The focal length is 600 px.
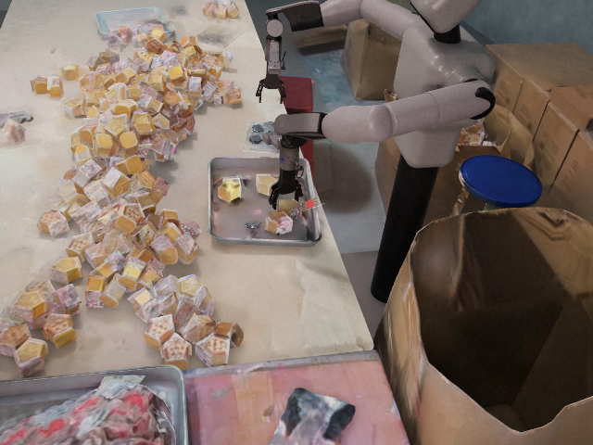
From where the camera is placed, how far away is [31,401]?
50.18 inches

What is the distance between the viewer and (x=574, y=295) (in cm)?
182.6

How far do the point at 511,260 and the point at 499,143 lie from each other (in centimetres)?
115.4

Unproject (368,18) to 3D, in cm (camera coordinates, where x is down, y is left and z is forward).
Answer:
(-68.7, -24.1, 200.4)

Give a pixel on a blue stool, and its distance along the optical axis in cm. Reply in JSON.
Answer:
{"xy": [513, 184], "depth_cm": 235.8}

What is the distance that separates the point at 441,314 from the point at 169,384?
833mm

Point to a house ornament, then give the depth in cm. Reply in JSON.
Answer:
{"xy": [293, 211], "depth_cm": 182.1}

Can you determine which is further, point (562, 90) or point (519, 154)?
point (519, 154)

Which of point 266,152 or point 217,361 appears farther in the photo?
point 266,152

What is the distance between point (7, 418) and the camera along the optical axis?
1.241 meters

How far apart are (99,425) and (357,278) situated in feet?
4.396

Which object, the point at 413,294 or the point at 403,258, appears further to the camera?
the point at 403,258

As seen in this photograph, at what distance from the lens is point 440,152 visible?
1.788 meters

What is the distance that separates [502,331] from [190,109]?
1.300m

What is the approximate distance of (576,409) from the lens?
121.0cm

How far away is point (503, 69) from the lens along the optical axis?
2.916m

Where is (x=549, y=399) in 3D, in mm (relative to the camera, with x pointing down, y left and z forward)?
(593, -852, 2004)

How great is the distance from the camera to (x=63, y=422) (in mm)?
1180

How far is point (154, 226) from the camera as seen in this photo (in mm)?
1642
